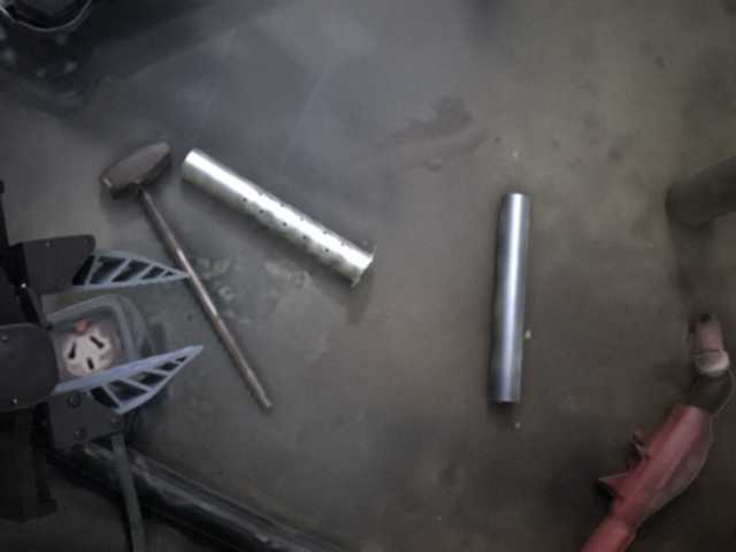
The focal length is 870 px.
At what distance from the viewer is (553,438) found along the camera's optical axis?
66.6 centimetres

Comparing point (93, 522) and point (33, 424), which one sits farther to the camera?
point (93, 522)

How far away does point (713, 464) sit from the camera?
0.689m

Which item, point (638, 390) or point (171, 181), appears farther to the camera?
point (638, 390)

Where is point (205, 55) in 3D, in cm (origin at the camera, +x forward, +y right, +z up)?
(65.4, -12.2, 16.5)

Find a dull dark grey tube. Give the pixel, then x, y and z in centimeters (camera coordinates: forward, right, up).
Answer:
(692, 198), at (67.3, 25.1, 6.0)

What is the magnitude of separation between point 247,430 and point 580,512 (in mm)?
259

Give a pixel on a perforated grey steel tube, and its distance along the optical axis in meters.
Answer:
[268, 207], 0.620 meters

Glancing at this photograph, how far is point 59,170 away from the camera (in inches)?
24.45

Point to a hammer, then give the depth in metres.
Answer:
(131, 174), 0.606 metres

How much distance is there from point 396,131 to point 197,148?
0.154m

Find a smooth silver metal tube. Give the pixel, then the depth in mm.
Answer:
(510, 314), 649 mm

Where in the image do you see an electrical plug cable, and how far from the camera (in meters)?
(138, 527), 0.575 meters

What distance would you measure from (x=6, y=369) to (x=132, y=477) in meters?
0.299

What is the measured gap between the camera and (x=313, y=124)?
663 mm

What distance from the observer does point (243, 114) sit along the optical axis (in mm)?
653

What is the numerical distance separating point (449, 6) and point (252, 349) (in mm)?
315

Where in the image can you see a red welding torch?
[653,478]

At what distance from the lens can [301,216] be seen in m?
0.625

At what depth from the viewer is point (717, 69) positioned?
0.740 meters

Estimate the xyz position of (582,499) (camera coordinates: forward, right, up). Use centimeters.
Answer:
(66.4, 16.3, -17.0)

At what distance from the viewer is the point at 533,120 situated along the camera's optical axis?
699mm

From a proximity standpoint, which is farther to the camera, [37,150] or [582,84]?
[582,84]
